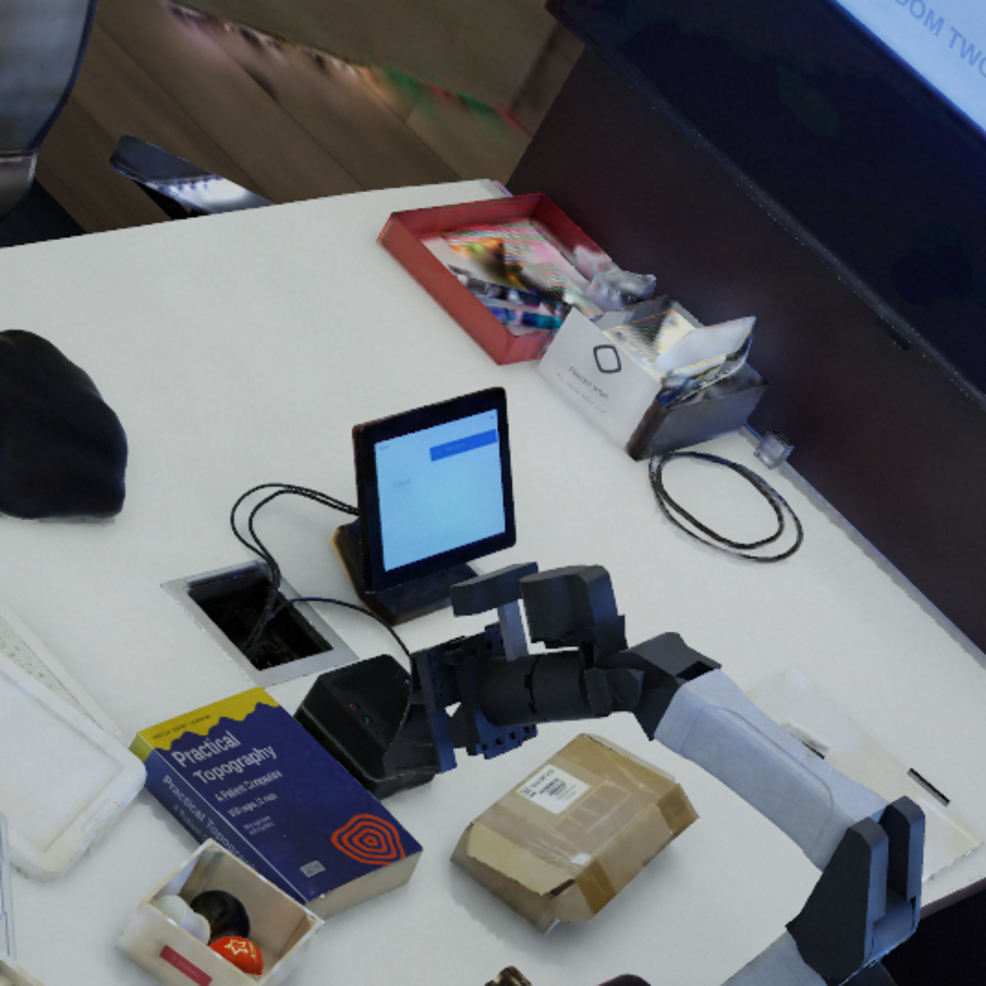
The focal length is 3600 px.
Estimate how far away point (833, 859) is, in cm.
273.9
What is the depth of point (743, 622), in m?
4.179
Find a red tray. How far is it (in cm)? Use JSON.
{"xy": [457, 216], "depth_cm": 455.3}
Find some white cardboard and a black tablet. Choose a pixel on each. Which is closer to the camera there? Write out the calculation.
White cardboard: pixel (603, 378), depth ≈ 434.3 cm
Black tablet: pixel (406, 461), depth ≈ 379.2 cm
Depths: 379.2 < 434.3
Closer: black tablet
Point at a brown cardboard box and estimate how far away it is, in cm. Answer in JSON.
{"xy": [515, 846], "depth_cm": 352.4}
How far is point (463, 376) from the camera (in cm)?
430.4
